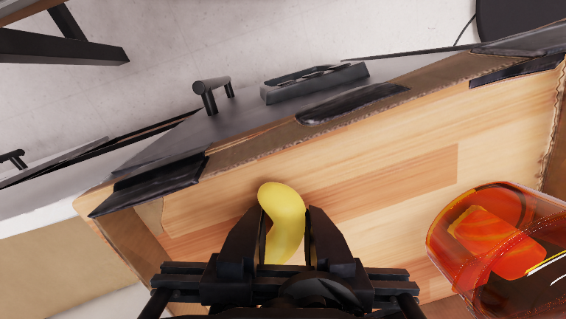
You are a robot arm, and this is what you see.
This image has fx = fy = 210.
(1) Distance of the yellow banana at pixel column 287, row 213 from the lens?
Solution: Approximately 10.6 centimetres
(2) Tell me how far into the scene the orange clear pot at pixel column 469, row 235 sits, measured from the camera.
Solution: Approximately 12.2 centimetres
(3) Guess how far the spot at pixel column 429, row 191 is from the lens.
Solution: Approximately 13.8 centimetres
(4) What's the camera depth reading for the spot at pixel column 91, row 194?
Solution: Approximately 11.4 centimetres
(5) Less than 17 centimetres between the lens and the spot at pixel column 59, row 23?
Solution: No
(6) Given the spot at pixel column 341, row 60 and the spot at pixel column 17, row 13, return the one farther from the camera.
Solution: The spot at pixel column 341, row 60
